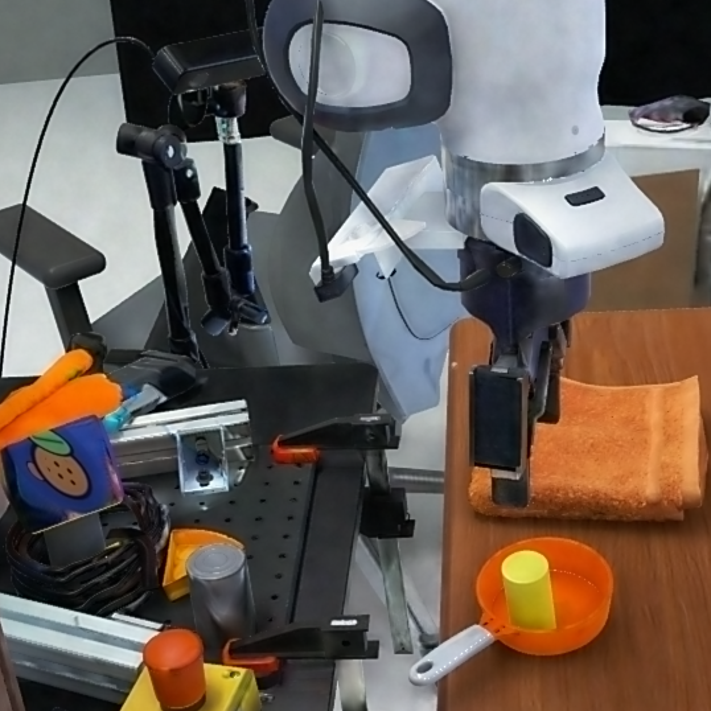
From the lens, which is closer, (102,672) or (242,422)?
(102,672)

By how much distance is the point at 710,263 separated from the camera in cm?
260.9

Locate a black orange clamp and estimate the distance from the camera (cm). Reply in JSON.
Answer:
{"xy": [362, 432], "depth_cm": 120.0}

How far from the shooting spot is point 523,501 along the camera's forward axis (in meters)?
0.842

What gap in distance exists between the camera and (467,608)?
3.195ft

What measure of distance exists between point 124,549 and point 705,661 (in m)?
0.427

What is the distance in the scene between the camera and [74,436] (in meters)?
1.022

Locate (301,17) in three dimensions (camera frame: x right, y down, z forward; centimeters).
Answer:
(-2.7, -17.2, 73.4)

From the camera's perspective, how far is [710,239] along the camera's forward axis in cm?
258.7

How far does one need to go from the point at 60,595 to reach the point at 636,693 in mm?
419

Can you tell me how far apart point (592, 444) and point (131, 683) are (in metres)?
0.387

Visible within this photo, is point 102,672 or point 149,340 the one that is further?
point 149,340

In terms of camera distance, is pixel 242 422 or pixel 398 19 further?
pixel 242 422

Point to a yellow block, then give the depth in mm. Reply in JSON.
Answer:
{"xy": [538, 607], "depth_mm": 907}

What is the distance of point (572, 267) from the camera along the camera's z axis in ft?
2.360

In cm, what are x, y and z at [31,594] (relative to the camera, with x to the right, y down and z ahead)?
(-24.1, 17.7, 105.8)

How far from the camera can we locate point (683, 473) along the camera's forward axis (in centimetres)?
102.9

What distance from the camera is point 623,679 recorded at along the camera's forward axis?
2.952ft
